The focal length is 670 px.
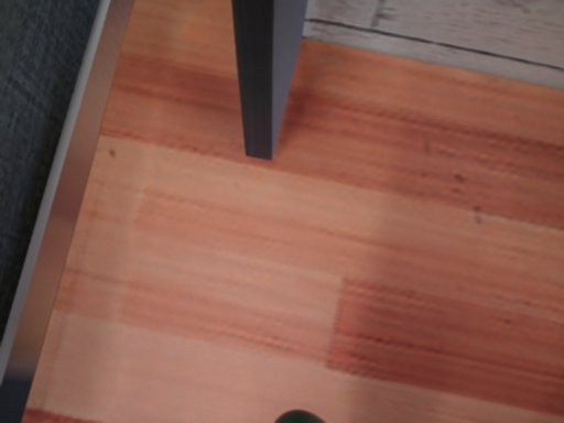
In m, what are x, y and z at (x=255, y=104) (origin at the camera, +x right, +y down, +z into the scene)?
(-0.007, -0.029, 0.183)

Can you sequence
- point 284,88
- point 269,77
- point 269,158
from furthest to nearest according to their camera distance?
point 269,158 > point 284,88 > point 269,77

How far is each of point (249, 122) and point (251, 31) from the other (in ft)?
0.172

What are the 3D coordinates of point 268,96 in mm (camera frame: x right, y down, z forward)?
(-4, -30, 177)

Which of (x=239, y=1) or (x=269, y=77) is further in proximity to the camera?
(x=269, y=77)

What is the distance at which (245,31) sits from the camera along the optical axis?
147mm

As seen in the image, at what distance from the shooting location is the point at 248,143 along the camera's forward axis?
214 mm

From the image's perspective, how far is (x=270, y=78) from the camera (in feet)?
0.547

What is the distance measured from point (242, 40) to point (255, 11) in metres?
0.013

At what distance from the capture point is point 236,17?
0.142 meters

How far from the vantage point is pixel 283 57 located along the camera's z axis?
0.579ft

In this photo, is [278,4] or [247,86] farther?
[247,86]

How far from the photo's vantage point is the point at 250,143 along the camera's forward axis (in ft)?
0.700

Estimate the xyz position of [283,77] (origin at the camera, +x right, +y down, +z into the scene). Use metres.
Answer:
(0.000, -0.038, 0.189)

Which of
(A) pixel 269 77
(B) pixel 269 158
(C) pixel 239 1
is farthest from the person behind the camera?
(B) pixel 269 158

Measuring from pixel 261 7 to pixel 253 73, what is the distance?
3.0cm

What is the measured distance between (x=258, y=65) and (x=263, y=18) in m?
0.022

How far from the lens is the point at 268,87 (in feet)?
0.563

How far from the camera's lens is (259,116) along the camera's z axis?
19.1 centimetres

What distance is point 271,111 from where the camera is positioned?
187 mm

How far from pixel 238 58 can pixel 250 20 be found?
1.9 cm

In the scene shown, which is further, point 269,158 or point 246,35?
point 269,158
